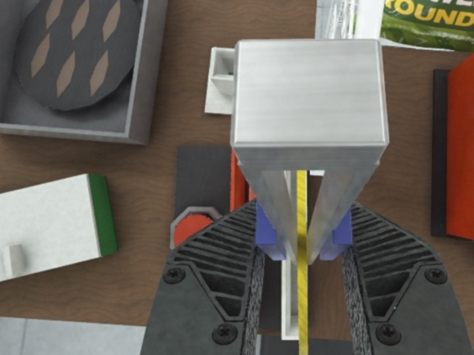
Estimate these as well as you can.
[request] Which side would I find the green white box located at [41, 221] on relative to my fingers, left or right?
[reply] left
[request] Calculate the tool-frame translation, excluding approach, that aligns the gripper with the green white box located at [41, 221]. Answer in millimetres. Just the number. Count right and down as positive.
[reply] [-232, 150]
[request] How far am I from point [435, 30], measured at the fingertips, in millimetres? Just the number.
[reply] 346
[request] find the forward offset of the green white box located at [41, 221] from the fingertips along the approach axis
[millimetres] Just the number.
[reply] 188
